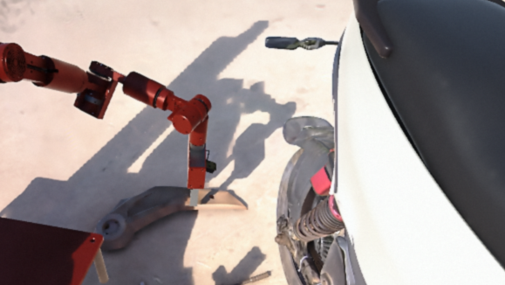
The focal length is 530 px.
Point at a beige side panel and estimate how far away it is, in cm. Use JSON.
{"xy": [161, 198], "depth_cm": 150.2}
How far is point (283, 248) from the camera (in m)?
1.276
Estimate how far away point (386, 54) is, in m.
0.685
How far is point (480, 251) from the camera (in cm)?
53.9
